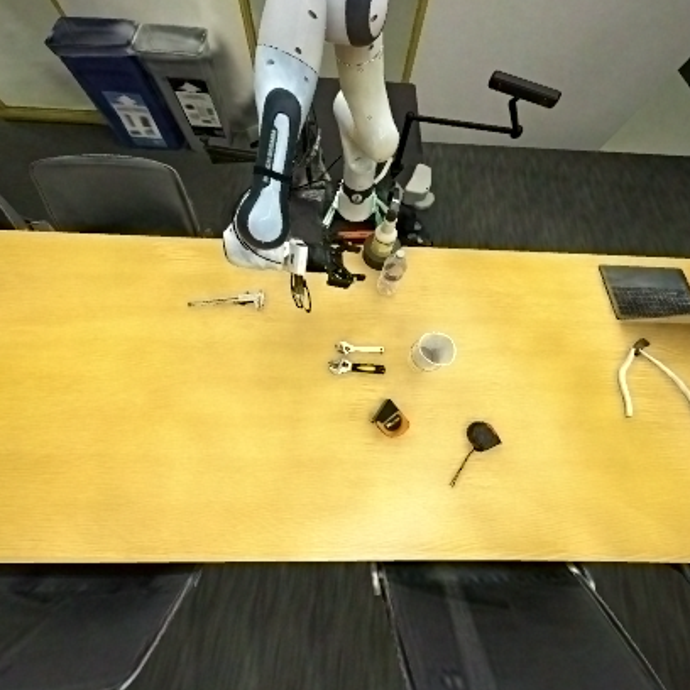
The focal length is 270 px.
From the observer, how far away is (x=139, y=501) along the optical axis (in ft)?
2.29

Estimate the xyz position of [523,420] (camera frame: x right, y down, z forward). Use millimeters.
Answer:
(512, 210, 810)

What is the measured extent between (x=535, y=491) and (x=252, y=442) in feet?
2.50

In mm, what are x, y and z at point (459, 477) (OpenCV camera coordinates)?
(302, 347, 758)

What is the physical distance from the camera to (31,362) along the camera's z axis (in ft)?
2.52

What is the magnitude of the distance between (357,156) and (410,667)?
1236 millimetres

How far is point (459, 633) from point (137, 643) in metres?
0.63

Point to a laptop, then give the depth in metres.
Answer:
(662, 295), 0.942 metres

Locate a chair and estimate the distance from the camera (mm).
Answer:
(464, 673), 548 mm

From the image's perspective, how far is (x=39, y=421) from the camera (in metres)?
0.73

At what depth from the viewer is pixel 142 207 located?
87.9cm

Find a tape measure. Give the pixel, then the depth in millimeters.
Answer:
(384,423), 734 millimeters

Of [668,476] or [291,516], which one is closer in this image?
[291,516]

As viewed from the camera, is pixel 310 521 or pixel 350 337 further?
pixel 350 337

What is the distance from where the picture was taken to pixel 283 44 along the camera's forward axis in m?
0.39

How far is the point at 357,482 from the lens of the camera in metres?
0.74

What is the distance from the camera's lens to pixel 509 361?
0.86 m

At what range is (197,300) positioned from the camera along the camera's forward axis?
0.85 meters

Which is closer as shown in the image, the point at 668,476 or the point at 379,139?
the point at 379,139

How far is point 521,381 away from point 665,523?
1.547 feet
